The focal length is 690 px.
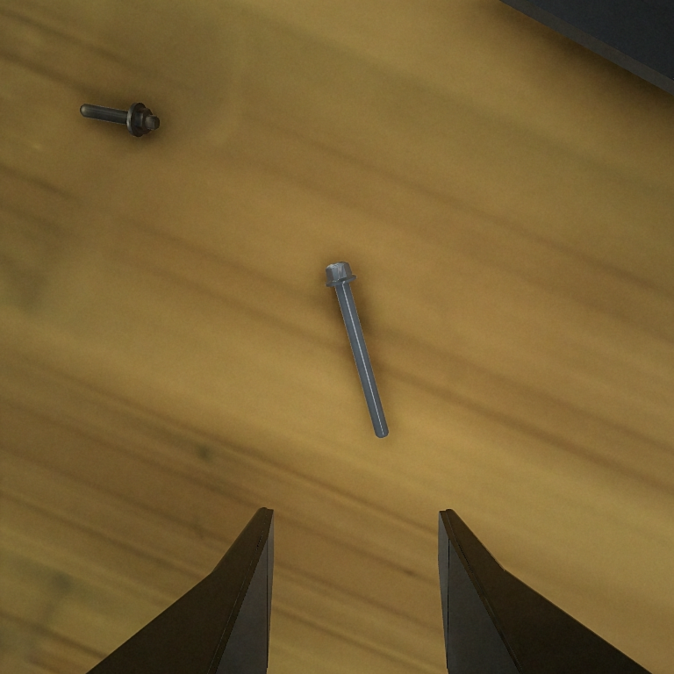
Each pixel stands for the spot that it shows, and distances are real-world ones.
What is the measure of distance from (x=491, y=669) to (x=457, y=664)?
0.02 meters

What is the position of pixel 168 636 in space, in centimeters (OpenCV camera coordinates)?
(-2.2, 3.9, 9.1)

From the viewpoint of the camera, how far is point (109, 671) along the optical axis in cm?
8.3

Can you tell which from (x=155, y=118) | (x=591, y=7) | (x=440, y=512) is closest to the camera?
(x=440, y=512)

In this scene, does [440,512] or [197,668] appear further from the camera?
[440,512]

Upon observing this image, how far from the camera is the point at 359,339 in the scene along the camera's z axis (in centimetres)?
22.3

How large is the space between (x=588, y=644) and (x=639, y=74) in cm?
15.5

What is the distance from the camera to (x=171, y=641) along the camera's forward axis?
90mm

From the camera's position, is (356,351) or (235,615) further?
(356,351)

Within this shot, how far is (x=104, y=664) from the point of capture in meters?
0.09

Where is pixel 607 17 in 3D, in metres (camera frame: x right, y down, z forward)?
(0.069, -0.081, 0.176)

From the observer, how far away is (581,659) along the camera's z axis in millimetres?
85

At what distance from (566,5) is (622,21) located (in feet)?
0.05

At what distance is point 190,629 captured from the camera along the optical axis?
3.64 inches

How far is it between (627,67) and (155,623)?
0.18 meters

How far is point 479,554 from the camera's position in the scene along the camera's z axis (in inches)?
4.51

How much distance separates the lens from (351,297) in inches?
8.67
